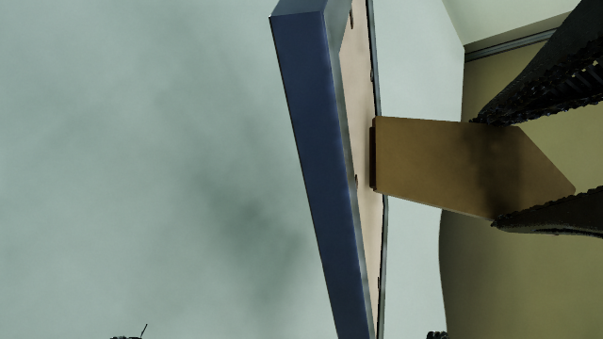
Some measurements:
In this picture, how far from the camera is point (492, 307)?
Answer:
Roughly 51.3 cm.
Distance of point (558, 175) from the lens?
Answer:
Roughly 25.1 cm.
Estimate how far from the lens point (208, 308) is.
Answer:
Roughly 23.6 cm.
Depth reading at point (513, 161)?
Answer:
Roughly 23.8 cm.
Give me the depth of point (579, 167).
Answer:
Roughly 54.4 cm.
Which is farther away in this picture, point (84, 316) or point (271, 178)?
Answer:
Point (271, 178).
